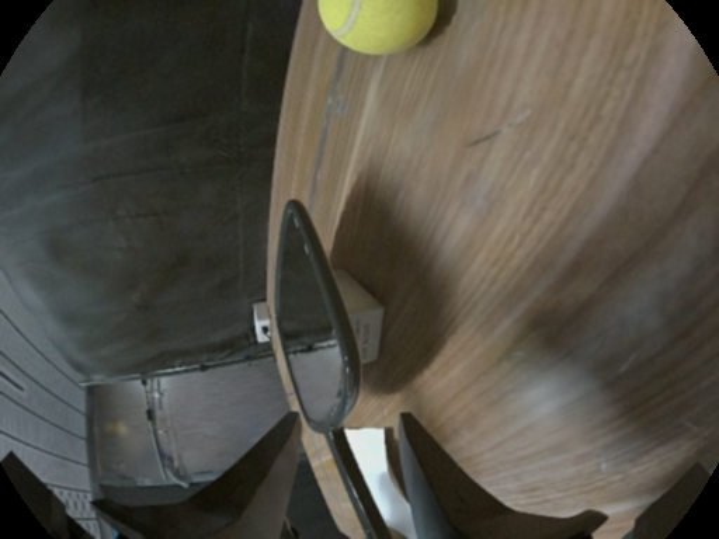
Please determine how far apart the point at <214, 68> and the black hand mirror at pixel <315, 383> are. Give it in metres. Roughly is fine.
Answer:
The distance is about 0.51m.
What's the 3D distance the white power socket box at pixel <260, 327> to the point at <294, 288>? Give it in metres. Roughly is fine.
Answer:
My estimate is 0.71m.
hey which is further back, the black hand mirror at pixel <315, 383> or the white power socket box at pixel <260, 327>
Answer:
The white power socket box, by depth.
